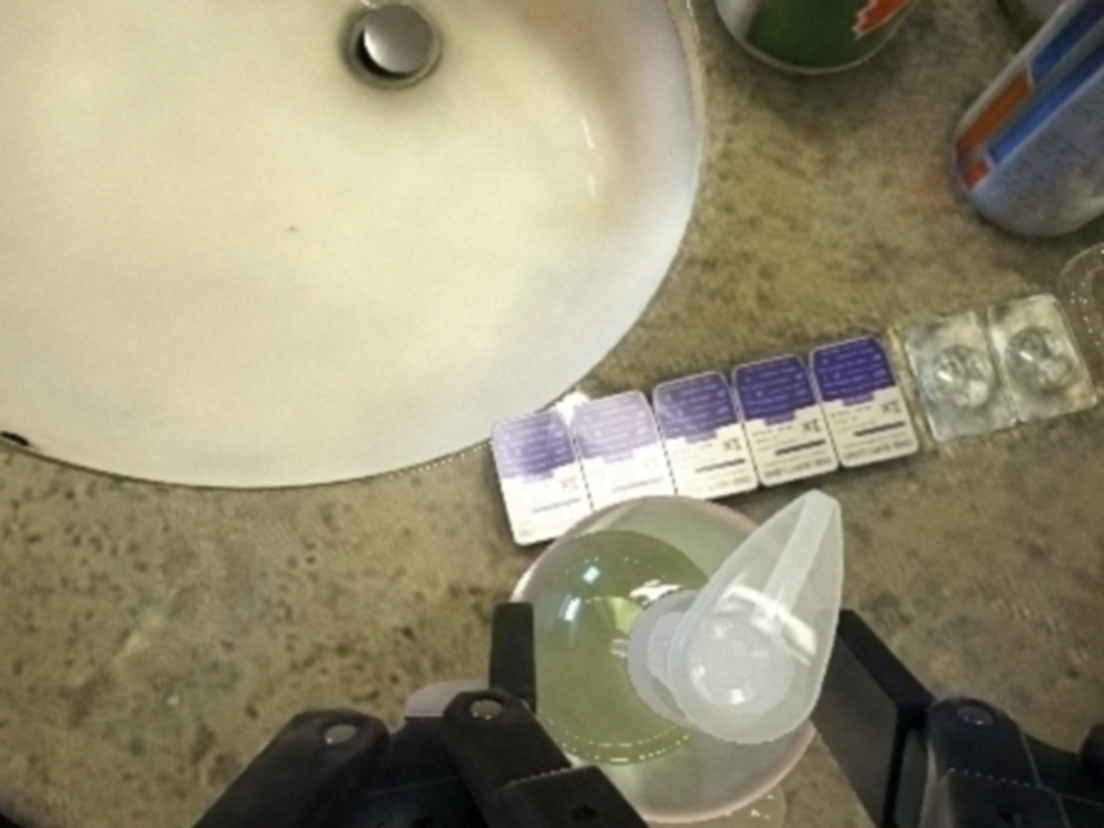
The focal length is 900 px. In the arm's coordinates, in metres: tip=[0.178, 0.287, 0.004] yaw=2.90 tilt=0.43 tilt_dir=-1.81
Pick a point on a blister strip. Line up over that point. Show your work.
Blister strip: at (817, 430)
Spot straight below the gripper: (641, 643)
Gap right in the image ≈ 0.079 m
Gap up in the image ≈ 0.073 m
Image right, in the arm's axes = (cos(yaw), sin(yaw)) = (cos(2.90), sin(2.90)) = (-0.971, 0.239)
Image up, in the arm's axes = (-sin(yaw), cos(yaw)) = (-0.239, -0.971)
Move = gap right × image right + gap up × image up = 0.079 × (-0.971, 0.239) + 0.073 × (-0.239, -0.971) = (-0.094, -0.052) m
Goal = tip + move = (0.178, 0.287) + (-0.094, -0.052) = (0.084, 0.235) m
Distance to move = √((-0.094)² + (-0.052)²) = 0.107 m
Lined up before the move (within 0.02 m)? 0.107 ≥ 0.02, so no
